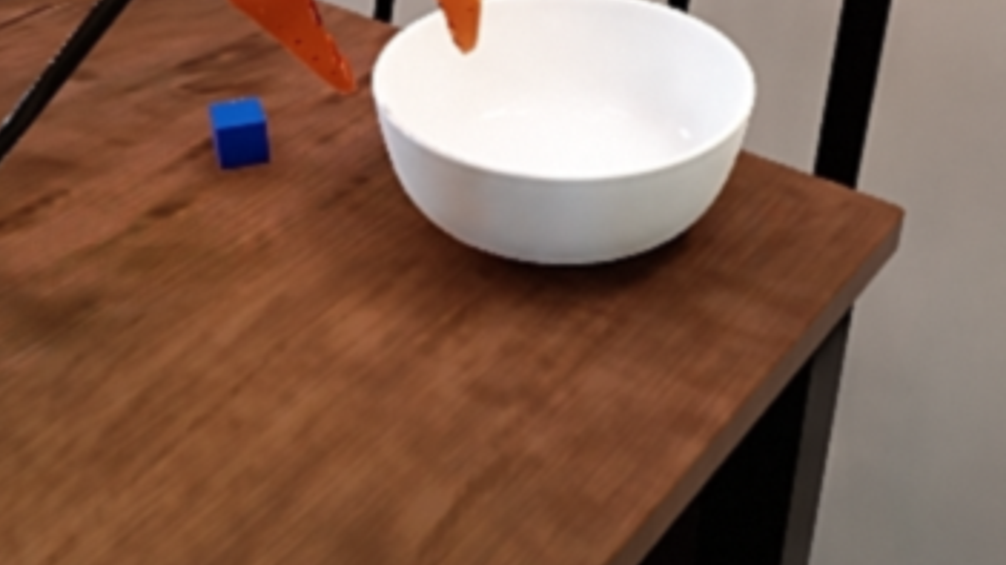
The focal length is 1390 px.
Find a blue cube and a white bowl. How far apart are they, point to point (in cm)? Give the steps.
Blue cube: pixel (230, 133), depth ≈ 53.2 cm
White bowl: pixel (594, 93), depth ≈ 55.9 cm
Offset in the image plane ≈ 14.1 cm
Depth offset = 55.9 - 53.2 = 2.7 cm
Distance = sqrt(offset in the image plane^2 + depth offset^2) = sqrt(14.1^2 + 2.7^2) = 14.4 cm
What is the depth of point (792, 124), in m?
0.96
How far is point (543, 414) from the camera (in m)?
0.43
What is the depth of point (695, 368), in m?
0.44
